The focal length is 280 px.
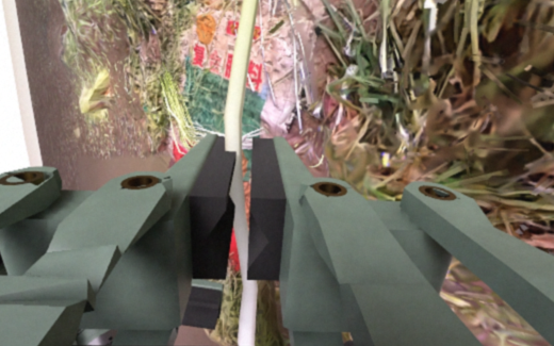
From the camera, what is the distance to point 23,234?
0.04m

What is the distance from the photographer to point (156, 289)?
49 millimetres

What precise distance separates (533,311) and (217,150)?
0.07 metres

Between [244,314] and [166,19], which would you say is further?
[166,19]

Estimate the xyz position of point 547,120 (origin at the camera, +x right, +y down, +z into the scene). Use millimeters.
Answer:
(222, -43, 241)

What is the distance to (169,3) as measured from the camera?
0.87 metres

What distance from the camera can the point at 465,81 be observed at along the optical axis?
0.968ft

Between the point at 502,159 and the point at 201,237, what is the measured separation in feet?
1.08

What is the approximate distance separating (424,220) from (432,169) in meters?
0.35

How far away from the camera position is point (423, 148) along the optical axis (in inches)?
13.40

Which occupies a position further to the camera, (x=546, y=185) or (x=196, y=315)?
(x=546, y=185)

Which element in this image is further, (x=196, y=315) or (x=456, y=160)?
(x=456, y=160)

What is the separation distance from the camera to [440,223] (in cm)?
4.3

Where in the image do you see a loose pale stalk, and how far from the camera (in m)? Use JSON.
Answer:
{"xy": [241, 228], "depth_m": 0.095}

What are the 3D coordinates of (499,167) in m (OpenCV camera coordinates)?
(0.216, -0.005, 0.284)

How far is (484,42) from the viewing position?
10.07 inches

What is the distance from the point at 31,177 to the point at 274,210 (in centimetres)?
4.5

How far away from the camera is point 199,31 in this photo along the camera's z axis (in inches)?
32.18
